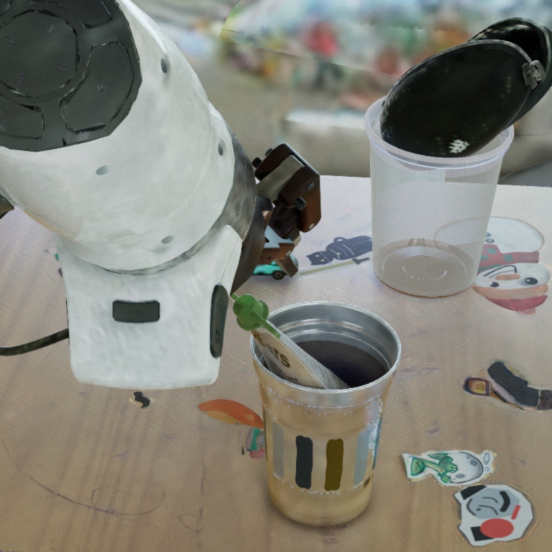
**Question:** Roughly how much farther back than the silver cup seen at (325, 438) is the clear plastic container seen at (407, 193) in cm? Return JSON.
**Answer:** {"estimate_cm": 21.8}

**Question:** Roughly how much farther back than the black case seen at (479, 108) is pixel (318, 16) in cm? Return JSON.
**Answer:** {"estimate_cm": 128.9}

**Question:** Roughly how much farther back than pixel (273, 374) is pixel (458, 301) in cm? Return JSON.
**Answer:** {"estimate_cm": 29.5}

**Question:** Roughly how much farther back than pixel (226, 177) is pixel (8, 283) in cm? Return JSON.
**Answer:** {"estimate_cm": 58.9}

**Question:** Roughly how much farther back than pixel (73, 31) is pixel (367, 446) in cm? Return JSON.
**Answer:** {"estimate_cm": 42.7}

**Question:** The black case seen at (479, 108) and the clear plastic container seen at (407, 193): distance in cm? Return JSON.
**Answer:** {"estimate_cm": 10.8}

